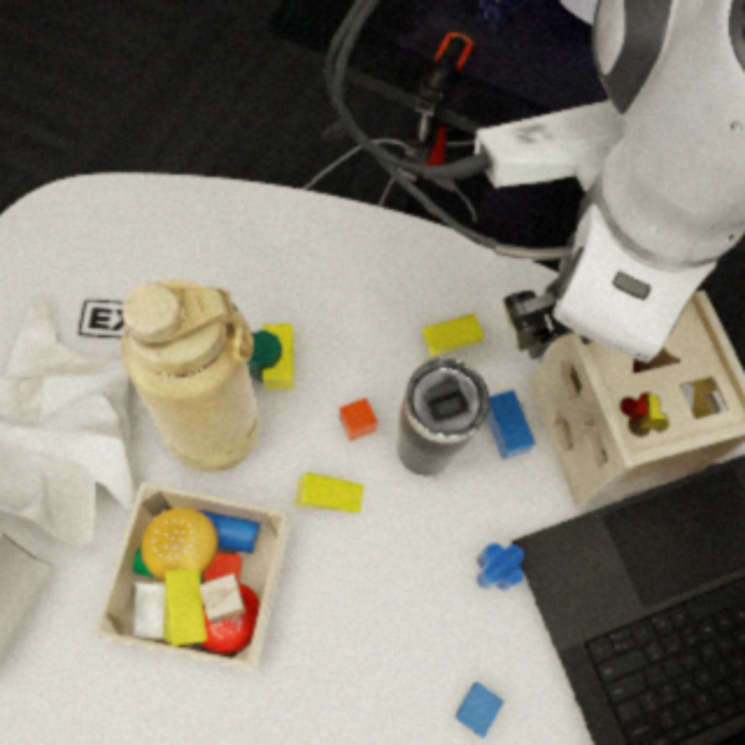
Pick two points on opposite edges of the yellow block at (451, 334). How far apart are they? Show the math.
Physical size: about 6.0 cm
Edge pixels: (426, 342), (479, 327)
Apparent size = sqrt((479 - 426)^2 + (342 - 327)^2) = 55 px
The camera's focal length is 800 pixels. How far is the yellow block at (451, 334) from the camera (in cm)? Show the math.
Depth = focal length * physical size / apparent size = 800 * 6.0 / 55 = 87.3 cm
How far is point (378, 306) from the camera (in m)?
0.86
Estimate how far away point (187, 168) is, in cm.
172.8
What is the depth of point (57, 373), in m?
0.77
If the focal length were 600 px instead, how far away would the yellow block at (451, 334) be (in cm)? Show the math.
Depth = focal length * physical size / apparent size = 600 * 6.0 / 55 = 65.5 cm
